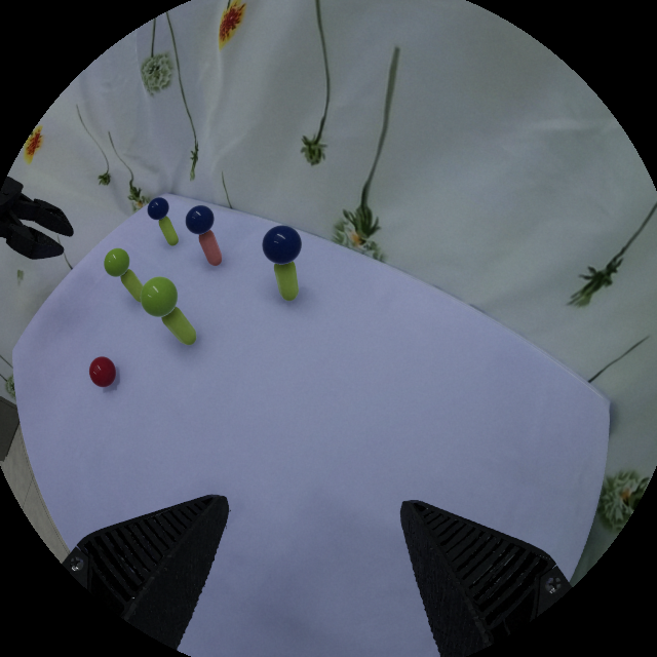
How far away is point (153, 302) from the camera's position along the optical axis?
15.9cm

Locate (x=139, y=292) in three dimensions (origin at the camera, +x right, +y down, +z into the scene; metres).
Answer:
(-0.241, -0.046, 0.245)

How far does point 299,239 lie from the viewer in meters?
0.20

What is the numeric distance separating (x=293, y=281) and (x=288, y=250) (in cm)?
4.4

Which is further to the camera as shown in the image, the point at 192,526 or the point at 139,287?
the point at 139,287

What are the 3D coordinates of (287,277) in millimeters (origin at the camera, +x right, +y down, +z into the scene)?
(-38, -47, 224)

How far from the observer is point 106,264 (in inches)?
7.49

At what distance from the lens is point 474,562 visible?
3.1 centimetres

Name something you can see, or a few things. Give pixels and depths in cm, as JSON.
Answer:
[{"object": "green ball", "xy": [154, 293], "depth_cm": 15.8}, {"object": "yellow green cylinder", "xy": [290, 294], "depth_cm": 24.3}, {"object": "salmon pink cylinder", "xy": [209, 242], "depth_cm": 25.8}]

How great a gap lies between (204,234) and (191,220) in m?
0.03

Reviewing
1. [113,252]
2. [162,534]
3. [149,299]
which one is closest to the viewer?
[162,534]

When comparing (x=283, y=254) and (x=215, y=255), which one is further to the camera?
(x=215, y=255)

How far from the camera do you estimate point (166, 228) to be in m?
0.29

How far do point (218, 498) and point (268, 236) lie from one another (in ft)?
0.60

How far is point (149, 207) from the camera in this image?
0.830 ft

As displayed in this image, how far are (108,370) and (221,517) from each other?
234 mm

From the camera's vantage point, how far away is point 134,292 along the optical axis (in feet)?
0.79

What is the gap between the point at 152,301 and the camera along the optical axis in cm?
15.8
